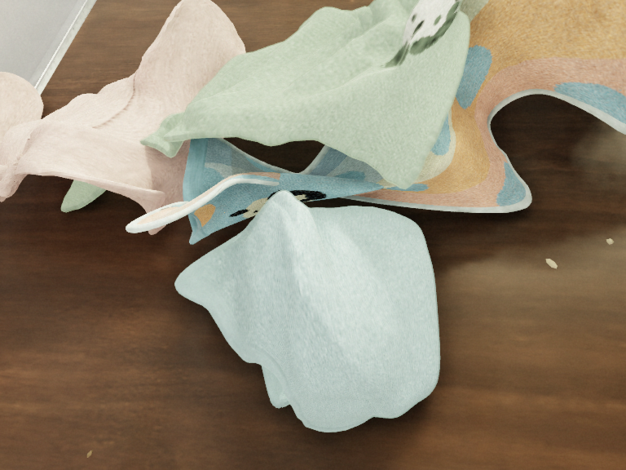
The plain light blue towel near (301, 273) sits 7.9in from the camera.
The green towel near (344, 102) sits 9.7in from the camera.
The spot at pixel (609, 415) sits 9.8in from the camera.
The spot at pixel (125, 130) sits 13.1in from the camera.
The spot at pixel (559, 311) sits 11.0in from the camera.
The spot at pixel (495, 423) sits 10.0in from the camera.
